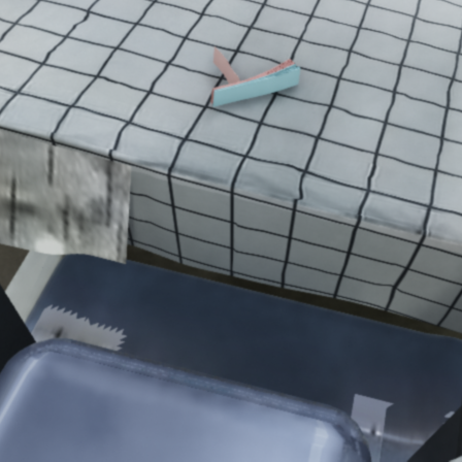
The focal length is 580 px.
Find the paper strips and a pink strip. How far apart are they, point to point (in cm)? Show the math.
Paper strips: pixel (279, 78), depth ≈ 47.2 cm
Pink strip: pixel (223, 61), depth ≈ 47.5 cm
Offset in the image plane ≈ 4.9 cm
Depth offset = 47.5 − 47.2 = 0.3 cm
Straight-line distance = √(offset in the image plane² + depth offset²) = √(4.9² + 0.3²) = 4.9 cm
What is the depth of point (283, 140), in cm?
45.1
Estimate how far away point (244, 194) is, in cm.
42.4
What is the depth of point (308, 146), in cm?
45.0
